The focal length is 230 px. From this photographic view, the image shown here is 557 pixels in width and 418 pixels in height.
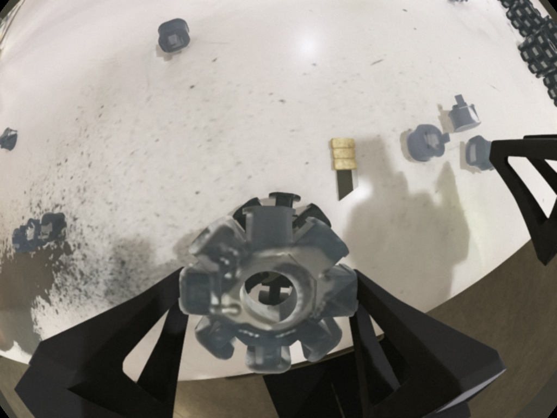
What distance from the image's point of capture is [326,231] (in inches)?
3.64

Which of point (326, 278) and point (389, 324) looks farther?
point (326, 278)

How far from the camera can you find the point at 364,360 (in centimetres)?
7.8

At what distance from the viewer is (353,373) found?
692 millimetres

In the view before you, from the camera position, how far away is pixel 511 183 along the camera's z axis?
0.09 m

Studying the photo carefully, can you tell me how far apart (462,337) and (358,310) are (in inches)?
2.08

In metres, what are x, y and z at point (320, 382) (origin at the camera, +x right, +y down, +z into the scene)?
(0.152, 0.634, 0.689)

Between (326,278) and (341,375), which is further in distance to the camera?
(341,375)

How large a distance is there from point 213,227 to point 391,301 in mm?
72

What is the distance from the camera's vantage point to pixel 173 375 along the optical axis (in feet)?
0.24

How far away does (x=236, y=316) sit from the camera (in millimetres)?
93

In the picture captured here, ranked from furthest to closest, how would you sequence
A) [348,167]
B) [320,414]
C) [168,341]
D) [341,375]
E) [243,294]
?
[320,414], [341,375], [348,167], [243,294], [168,341]

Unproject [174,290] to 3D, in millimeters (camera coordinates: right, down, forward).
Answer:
(-42, 33, 85)

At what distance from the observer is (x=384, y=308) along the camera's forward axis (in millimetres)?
68

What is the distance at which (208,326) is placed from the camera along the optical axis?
4.02 inches

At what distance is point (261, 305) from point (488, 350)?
102 mm

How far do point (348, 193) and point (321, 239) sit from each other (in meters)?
0.10
